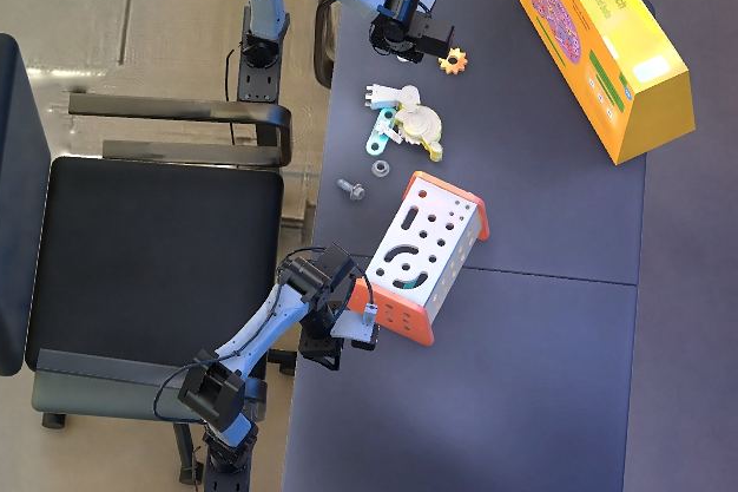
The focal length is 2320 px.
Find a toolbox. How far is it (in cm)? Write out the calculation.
Position in the image: (422, 307)
Endpoints: (389, 328), (458, 189)
Span in pixels = √((458 − 389)² + (328 − 189)²) = 155 px
Physical span ≈ 28.4 cm
Depth = focal length × physical span ÷ span in pixels = 2320 × 28.4 ÷ 155 = 425.1 cm
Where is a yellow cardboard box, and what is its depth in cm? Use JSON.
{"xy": [614, 89], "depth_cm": 416.9}
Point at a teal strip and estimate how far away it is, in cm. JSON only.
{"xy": [382, 139], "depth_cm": 437.5}
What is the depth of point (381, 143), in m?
4.373
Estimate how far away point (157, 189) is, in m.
4.511
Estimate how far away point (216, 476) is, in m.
4.134
